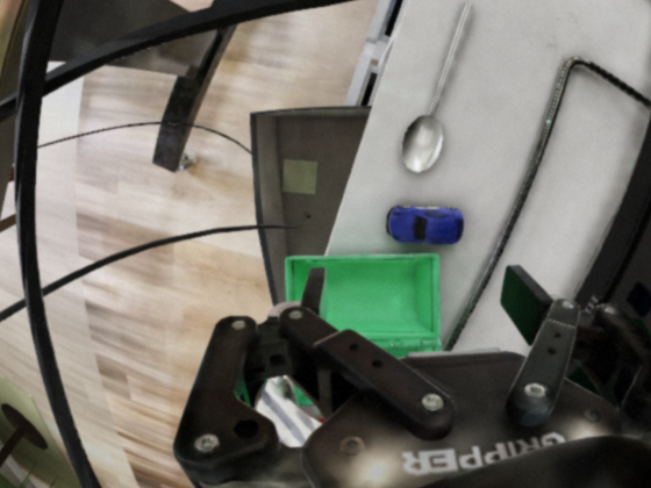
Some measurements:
| estimated 3D distance, the teaspoon at (415, 146) to the note at (298, 181) | 25 cm |
| camera range to the note at (298, 181) | 50 cm |
| the surface at (434, 114) camera range | 27 cm |
| the blue toy car at (426, 220) distance from the surface at (434, 114) | 9 cm |
| depth to the teaspoon at (415, 146) | 28 cm |
| the blue toy car at (426, 220) depth | 28 cm |
